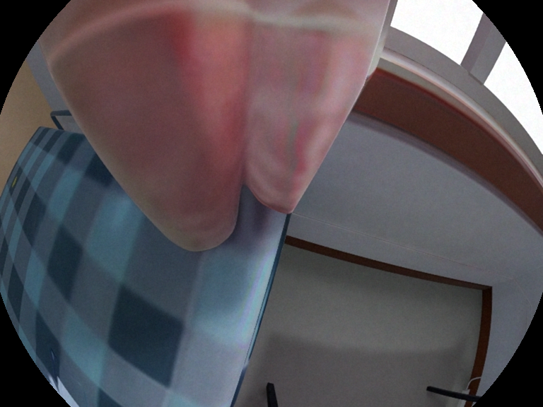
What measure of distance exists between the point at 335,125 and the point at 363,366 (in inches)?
37.57

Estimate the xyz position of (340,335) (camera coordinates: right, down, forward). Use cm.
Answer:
(28.7, 54.8, 65.7)

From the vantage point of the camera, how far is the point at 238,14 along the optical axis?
4.3 centimetres

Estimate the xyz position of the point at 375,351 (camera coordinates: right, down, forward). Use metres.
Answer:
(0.456, 0.652, 0.609)

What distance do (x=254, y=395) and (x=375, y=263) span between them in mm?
758

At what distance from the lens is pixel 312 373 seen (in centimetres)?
57.2

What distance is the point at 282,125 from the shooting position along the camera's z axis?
12.1cm

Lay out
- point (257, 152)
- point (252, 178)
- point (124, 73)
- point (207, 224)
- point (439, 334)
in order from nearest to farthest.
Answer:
point (124, 73)
point (207, 224)
point (257, 152)
point (252, 178)
point (439, 334)

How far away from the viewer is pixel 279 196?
0.184 meters

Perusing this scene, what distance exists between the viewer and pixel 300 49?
0.076 metres

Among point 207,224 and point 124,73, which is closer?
point 124,73

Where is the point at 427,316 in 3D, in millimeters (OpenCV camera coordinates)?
(804, 582, 670)

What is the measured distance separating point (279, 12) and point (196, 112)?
0.078 m

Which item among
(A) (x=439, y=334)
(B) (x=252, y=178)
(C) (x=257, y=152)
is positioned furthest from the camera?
(A) (x=439, y=334)

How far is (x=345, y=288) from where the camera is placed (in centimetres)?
75.9

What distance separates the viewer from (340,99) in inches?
3.40

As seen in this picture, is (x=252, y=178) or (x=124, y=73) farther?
(x=252, y=178)

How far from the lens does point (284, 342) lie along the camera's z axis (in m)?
0.642

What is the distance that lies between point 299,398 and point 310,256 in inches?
25.21

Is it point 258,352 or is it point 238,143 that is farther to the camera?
point 258,352

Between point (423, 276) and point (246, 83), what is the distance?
1099mm

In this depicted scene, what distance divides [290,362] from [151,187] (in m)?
0.833

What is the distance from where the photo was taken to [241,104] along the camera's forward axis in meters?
0.083
